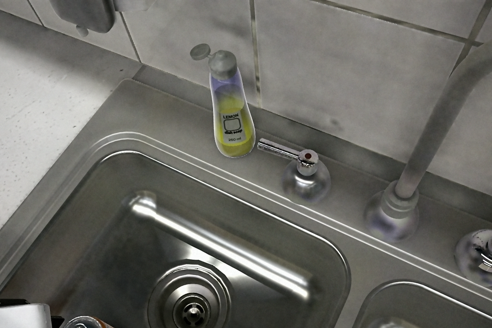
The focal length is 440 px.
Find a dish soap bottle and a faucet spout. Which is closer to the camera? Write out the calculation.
Dish soap bottle: at (236, 126), depth ≈ 51.0 cm
Faucet spout: at (426, 141), depth ≈ 35.4 cm
Compare the depths: 35.4 < 51.0
Answer: faucet spout
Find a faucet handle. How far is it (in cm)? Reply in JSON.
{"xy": [309, 163], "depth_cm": 47.5}
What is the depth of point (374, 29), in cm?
39.7
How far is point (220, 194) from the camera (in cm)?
55.8
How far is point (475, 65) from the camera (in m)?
0.271
